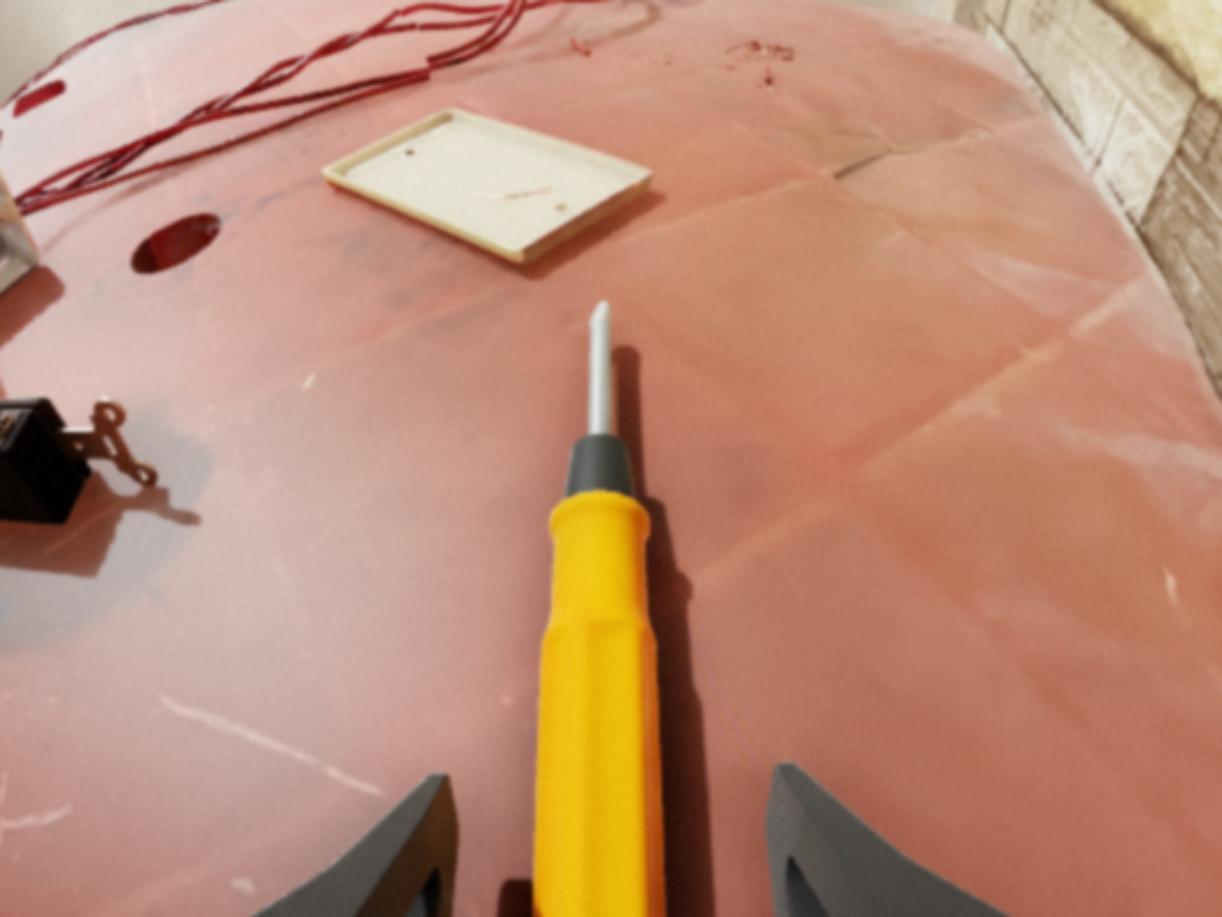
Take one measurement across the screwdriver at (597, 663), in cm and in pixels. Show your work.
Physical span ≈ 2.1 cm
Opposite edges: (539, 663), (656, 663)
Span in the image = 656 - 539 = 117 px
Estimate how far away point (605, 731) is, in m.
0.12
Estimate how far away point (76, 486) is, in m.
0.17
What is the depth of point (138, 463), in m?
0.16
